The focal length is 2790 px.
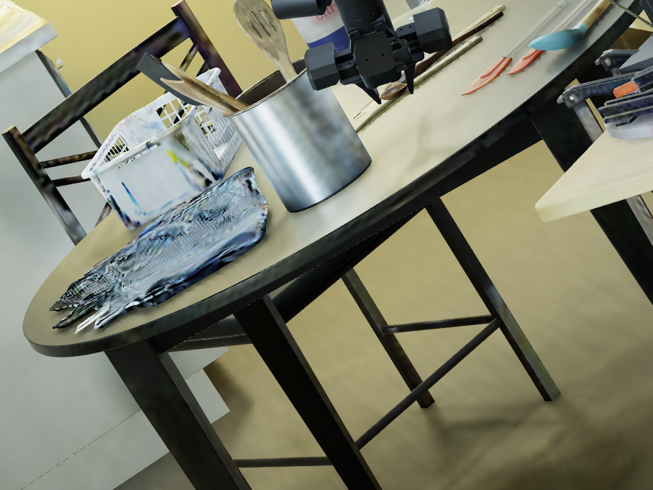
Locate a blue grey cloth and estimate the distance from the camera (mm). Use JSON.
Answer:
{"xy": [172, 239], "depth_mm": 3860}

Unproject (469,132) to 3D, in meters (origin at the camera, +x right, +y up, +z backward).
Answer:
(0.181, 0.143, -3.525)

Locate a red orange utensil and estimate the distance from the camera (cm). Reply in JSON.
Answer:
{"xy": [495, 66], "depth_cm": 373.0}

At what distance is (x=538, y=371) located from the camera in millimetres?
4830

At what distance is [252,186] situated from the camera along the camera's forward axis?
387.4cm

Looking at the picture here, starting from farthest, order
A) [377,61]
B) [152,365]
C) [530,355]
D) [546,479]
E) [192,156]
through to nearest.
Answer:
[530,355] > [546,479] > [192,156] > [152,365] > [377,61]

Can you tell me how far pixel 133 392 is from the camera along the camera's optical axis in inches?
147.00

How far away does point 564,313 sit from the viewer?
17.156ft

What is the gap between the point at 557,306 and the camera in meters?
5.288

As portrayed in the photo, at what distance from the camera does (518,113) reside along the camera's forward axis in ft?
11.485

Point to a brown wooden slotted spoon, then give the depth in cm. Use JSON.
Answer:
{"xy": [261, 36], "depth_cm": 371.0}

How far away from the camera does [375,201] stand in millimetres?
3484

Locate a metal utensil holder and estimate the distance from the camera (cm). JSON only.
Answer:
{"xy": [289, 147], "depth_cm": 361.0}

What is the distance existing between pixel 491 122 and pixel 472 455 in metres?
1.419

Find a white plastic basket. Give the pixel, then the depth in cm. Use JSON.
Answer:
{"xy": [157, 164], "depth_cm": 409.3}

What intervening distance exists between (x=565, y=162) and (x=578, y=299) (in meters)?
1.671

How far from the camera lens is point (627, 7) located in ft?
11.951

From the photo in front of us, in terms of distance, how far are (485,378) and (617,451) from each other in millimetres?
706

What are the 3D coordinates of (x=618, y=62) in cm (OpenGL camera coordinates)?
(35.6, 22.2, -341.1)

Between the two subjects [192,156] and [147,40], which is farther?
[147,40]

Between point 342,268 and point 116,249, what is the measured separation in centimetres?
64.9
